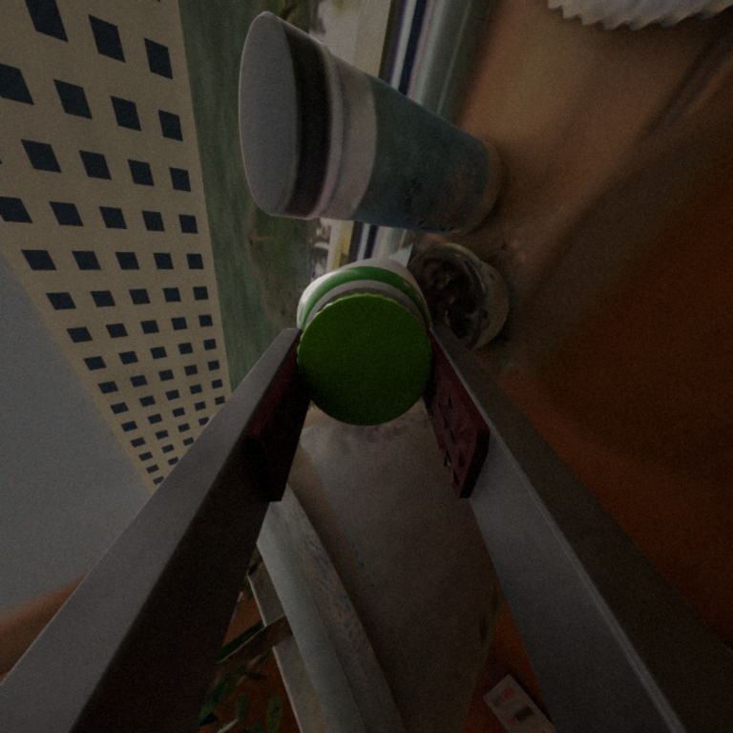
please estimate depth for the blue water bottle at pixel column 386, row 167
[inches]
4.6 in

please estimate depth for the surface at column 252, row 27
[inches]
3.7 in

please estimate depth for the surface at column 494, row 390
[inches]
1.7 in

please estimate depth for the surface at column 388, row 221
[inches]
5.9 in

